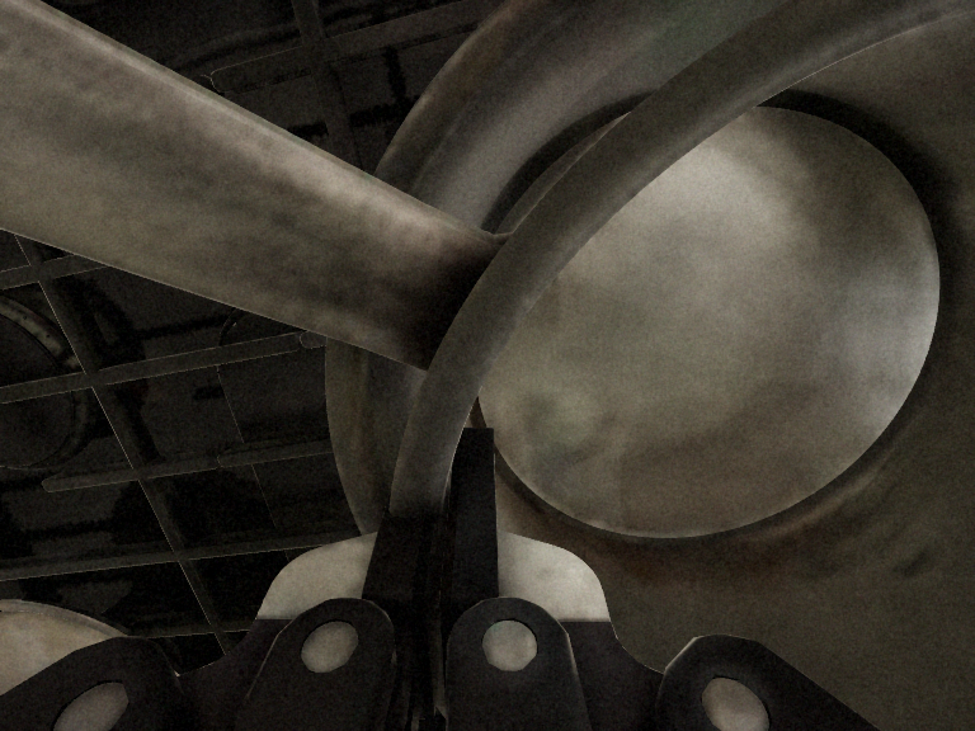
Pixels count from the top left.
**The black stovetop at (221, 616), relative to the gripper: left side or right side?**
left

